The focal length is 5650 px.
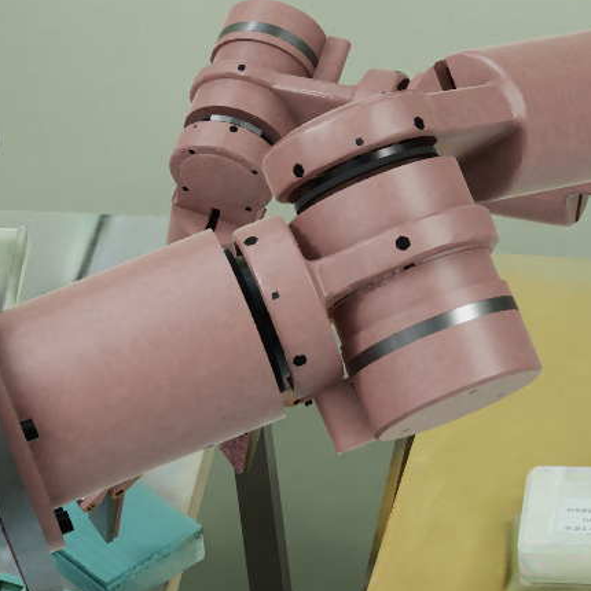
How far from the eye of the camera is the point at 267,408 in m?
2.569

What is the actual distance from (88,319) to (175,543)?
650 mm

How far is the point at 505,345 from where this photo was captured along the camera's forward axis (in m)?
2.560

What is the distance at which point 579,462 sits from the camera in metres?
3.454

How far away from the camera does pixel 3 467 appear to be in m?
2.504

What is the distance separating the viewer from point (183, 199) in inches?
114.63

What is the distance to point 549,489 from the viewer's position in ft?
11.126

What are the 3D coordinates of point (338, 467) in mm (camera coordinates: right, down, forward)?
(31, 124, 4058)

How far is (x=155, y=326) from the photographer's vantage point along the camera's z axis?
2.546 metres

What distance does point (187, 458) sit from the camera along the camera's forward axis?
3.279 meters

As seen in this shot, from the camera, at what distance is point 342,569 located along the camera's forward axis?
412.1cm

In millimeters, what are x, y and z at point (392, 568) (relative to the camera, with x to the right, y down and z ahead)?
(58, 164, 3391)

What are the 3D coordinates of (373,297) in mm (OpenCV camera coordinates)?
(35, 1, 2562)
